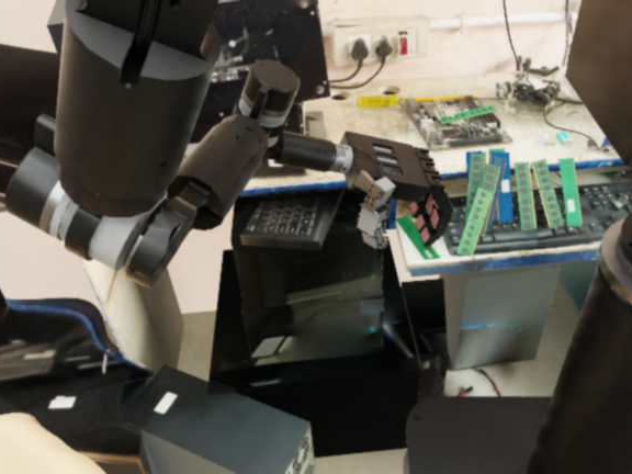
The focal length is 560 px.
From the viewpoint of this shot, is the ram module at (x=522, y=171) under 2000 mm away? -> Yes.
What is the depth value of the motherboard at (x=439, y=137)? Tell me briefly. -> About 1146 mm.
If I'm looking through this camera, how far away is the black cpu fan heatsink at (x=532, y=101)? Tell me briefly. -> Approximately 1216 mm.
